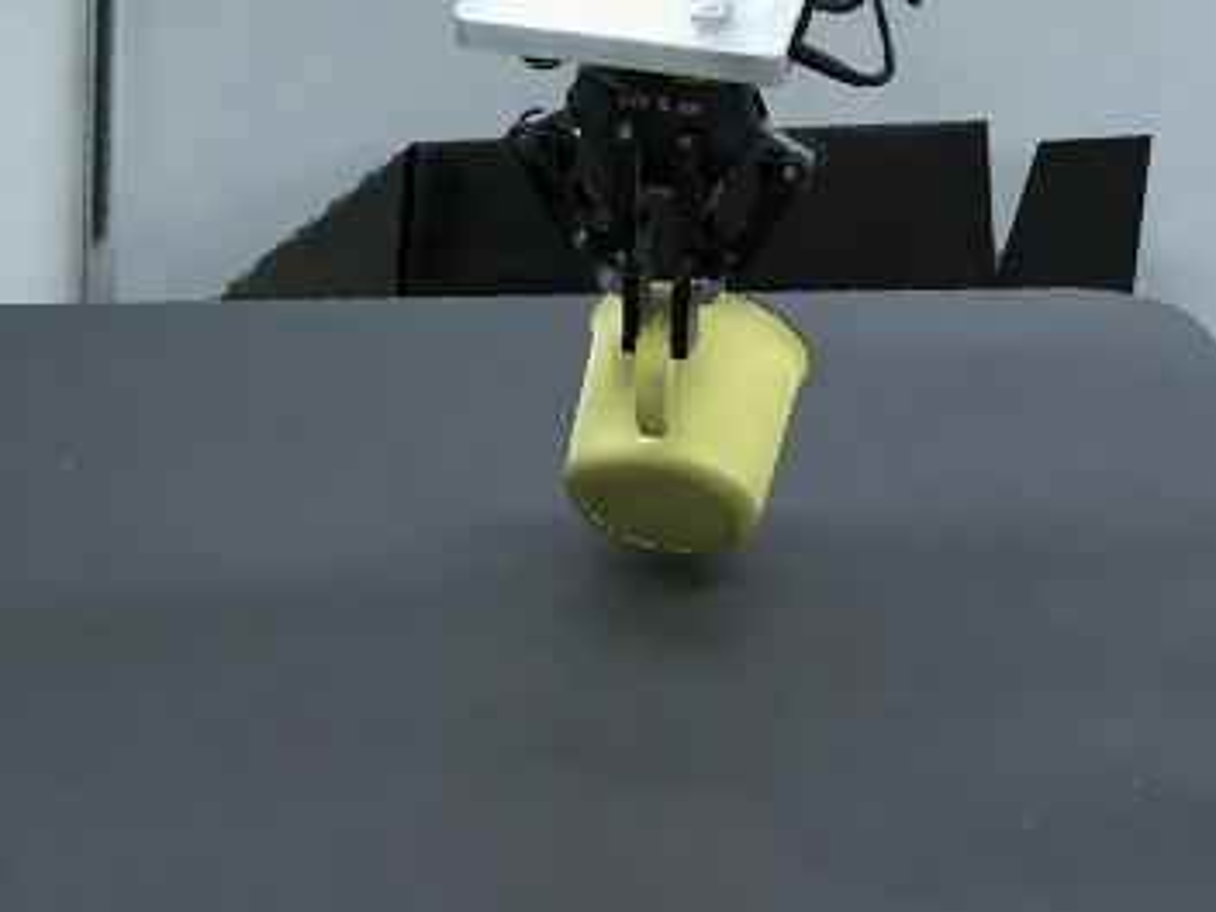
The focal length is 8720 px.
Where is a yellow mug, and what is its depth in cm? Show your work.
Position in the image: (665, 419)
Endpoints: (580, 400), (784, 435)
Size in the image = sqrt((784 - 580)^2 + (435 - 400)^2) = 207 px
Actual size ≈ 8.8 cm
Distance from the camera = focal length * actual size / size in the image = 8720 * 8.8 / 207 = 370.7 cm
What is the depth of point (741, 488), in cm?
370.5
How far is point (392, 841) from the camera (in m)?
3.403
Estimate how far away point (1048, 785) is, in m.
3.514
